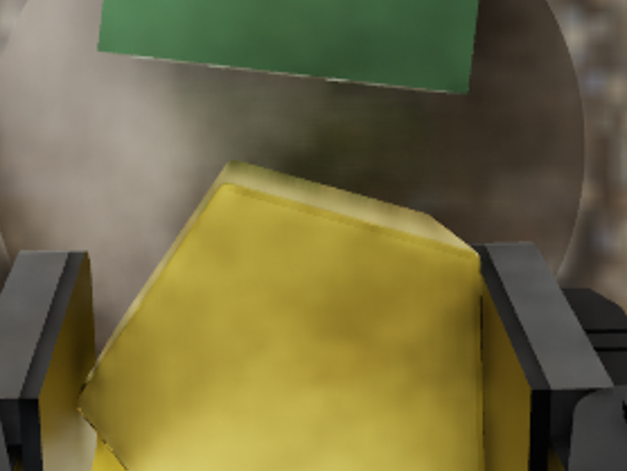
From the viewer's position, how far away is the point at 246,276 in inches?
5.62

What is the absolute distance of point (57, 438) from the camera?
0.130m

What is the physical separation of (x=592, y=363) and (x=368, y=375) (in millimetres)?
26

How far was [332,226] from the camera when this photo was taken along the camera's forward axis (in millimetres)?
143

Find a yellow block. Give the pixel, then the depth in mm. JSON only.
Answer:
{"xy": [276, 413], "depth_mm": 144}

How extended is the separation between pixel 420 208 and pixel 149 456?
6.5 cm

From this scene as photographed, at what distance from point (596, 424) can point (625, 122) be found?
0.299 feet

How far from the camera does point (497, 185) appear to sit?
198mm

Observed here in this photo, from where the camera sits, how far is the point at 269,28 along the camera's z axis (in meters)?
0.157

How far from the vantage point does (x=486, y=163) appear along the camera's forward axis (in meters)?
0.197

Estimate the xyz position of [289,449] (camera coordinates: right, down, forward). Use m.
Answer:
(-0.002, 0.020, 0.145)

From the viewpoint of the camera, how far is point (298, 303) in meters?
0.143

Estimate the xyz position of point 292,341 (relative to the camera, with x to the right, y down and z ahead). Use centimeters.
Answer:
(-0.2, 1.0, 14.4)

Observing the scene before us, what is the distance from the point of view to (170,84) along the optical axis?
0.194 m
